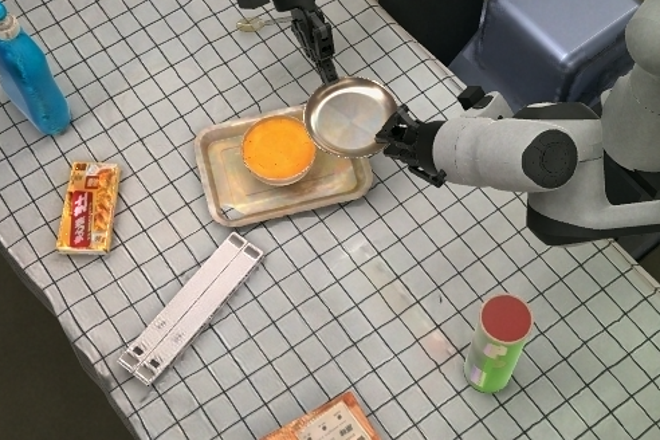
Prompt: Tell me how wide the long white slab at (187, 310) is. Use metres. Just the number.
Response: 0.06

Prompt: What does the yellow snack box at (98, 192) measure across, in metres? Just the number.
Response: 0.08

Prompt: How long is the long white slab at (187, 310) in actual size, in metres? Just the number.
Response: 0.26

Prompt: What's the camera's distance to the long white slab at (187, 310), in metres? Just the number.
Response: 1.52

